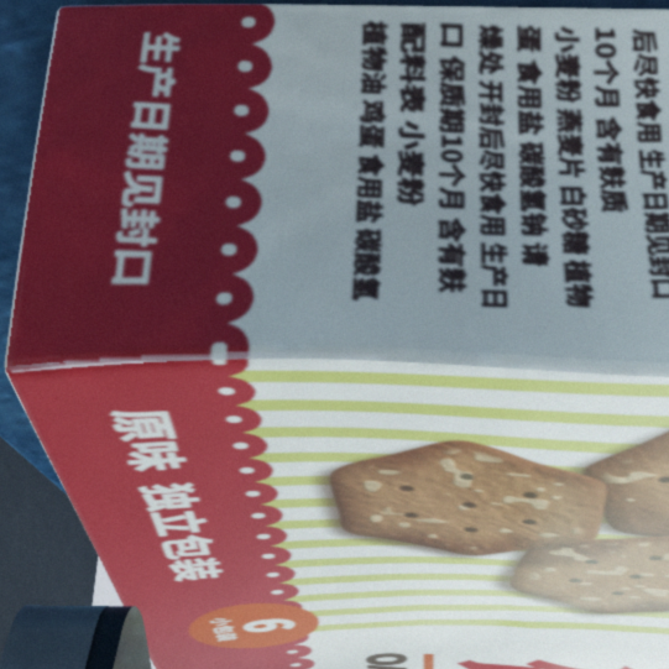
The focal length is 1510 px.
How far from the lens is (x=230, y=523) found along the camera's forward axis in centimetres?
17.8

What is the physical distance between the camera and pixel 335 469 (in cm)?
16.6

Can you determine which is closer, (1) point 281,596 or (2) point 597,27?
(2) point 597,27

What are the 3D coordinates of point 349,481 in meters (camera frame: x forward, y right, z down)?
(0.169, 0.002, 0.016)

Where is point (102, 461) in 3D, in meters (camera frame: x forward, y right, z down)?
(0.163, -0.025, 0.014)

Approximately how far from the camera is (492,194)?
0.16 m

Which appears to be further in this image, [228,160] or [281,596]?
[281,596]

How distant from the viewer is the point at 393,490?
0.17 metres

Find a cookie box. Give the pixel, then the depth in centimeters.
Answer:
[332,320], 14.6 centimeters

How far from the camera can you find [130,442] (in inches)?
6.27

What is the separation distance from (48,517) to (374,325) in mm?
393

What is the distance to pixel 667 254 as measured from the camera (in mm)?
151

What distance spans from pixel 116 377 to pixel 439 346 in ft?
0.10

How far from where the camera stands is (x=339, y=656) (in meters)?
0.22

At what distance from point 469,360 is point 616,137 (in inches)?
1.33

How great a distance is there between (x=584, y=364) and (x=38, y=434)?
5.7cm

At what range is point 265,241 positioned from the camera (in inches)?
6.00

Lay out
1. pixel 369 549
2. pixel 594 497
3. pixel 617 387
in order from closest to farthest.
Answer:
1. pixel 617 387
2. pixel 594 497
3. pixel 369 549
